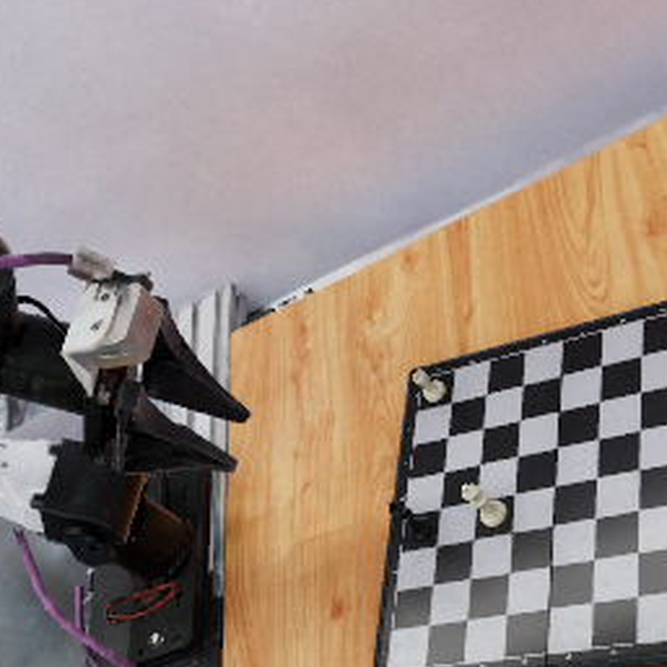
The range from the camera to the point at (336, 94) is 1.12 metres.
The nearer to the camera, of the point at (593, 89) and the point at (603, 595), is the point at (603, 595).
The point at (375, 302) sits 1.14 metres from the camera.
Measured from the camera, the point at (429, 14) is 1.06 metres away.
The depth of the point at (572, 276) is 1.02 metres.
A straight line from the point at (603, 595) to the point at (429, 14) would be 0.51 metres long.
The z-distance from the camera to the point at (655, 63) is 1.10 metres.
